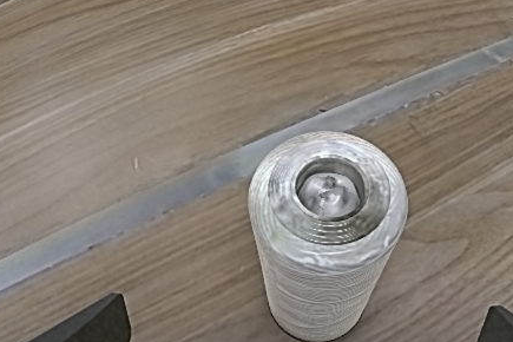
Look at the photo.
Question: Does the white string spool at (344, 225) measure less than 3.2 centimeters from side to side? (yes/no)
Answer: No.

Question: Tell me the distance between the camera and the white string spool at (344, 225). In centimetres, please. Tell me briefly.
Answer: Roughly 13.3 centimeters.

